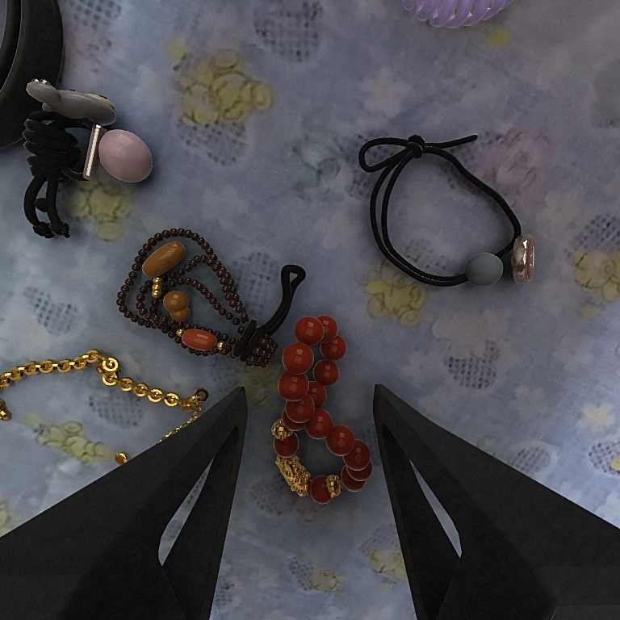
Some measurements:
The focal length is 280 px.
left or right of the gripper, the surface at (411, 76)?
right

from the fingertips, is the grey bear hair tie near (136, 165) under 5 in away
True or false?
True

Which way is the black cord hair tie near (523, 247) from the gripper, left or right?
right

sideways and vertical correction to aim the gripper at the surface at (492, 26), in inches? Just the number. Count left and down as positive.
-2.5, -5.0

How far is the surface at (398, 124) from the tool's pointing line, up or down, in the wrist camera image, in inches? Just the number. Count down as positive.
-3.9

